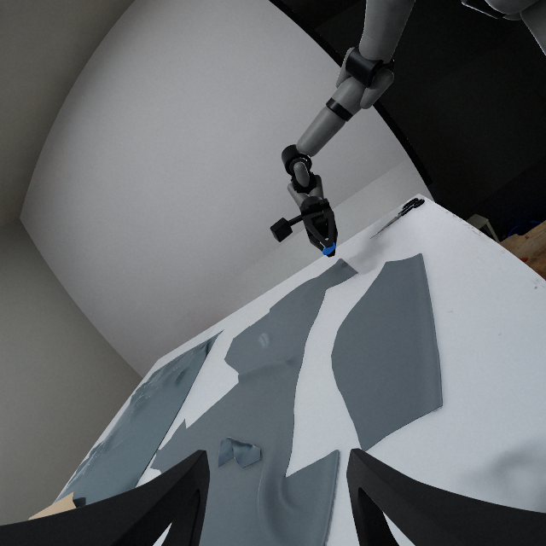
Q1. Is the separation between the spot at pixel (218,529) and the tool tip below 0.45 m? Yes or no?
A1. yes

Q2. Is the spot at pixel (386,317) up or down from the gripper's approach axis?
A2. down

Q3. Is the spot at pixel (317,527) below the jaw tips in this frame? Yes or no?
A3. yes

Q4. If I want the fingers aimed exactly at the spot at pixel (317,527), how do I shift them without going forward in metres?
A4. 0.043 right and 0.197 down

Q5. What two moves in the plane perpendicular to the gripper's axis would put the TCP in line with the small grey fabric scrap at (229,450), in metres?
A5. 0.076 left and 0.254 down

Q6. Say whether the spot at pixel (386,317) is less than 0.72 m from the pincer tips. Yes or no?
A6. yes

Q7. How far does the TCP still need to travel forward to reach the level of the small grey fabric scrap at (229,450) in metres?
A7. 0.294

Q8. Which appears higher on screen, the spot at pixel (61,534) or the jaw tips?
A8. the jaw tips

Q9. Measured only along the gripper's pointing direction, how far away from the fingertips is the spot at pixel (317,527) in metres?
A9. 0.096

